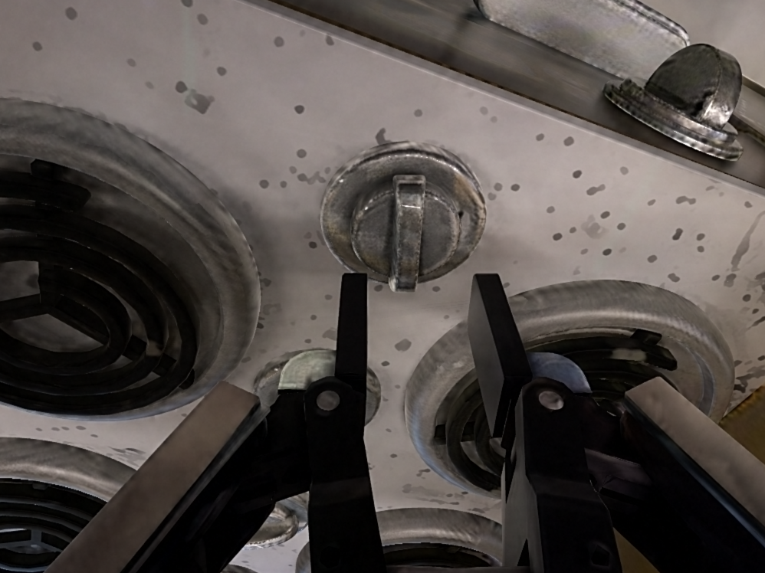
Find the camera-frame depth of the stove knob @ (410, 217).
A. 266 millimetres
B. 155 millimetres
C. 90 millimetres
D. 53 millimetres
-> B
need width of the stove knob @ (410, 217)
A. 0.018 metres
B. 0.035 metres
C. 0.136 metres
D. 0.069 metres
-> B
